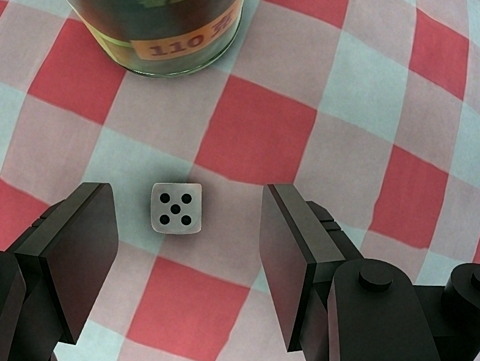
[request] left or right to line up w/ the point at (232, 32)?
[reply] right
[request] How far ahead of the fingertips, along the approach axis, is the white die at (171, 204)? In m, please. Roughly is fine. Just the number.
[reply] 0.03
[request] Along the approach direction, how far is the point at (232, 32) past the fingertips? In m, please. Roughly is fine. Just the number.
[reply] 0.06
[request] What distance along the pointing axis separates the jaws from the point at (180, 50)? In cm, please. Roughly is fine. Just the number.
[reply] 4
